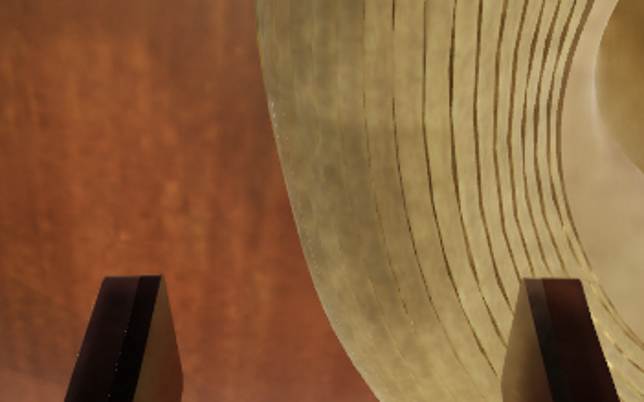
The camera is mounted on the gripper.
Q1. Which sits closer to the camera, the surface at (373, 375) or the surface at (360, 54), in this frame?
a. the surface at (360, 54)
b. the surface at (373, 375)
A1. a.

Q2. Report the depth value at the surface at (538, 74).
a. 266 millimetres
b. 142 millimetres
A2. b.

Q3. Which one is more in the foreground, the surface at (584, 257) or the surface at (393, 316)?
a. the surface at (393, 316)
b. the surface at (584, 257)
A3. a.

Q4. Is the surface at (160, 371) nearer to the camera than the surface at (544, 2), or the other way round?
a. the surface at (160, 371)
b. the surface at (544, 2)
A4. a.

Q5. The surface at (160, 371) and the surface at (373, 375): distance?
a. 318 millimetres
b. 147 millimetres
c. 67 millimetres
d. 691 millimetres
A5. c.

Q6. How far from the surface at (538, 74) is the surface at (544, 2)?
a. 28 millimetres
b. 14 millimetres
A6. b.

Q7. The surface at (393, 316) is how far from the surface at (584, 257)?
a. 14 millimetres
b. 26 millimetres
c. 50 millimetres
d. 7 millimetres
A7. c.

